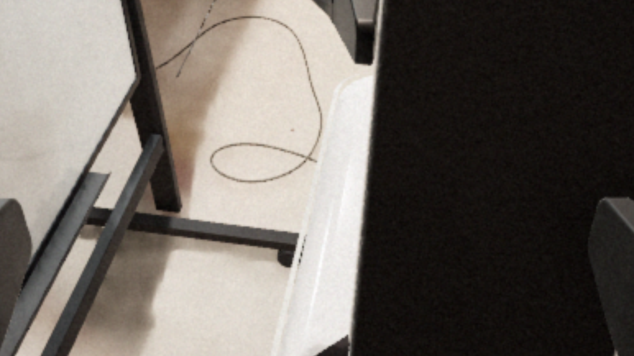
how far between pixel x=395, y=143 and pixel x=247, y=33
1: 90.1cm
2: 130.4cm
3: 62.2cm
4: 188.8cm
-> 4
How far from the camera would you say pixel x=36, y=25 is?
1: 36.4cm
2: 286.6cm
3: 72.5cm
4: 144.1cm
-> 3
What's the range from the camera to pixel x=247, y=33?
1: 103.9cm
2: 195.9cm
3: 369.1cm
-> 2
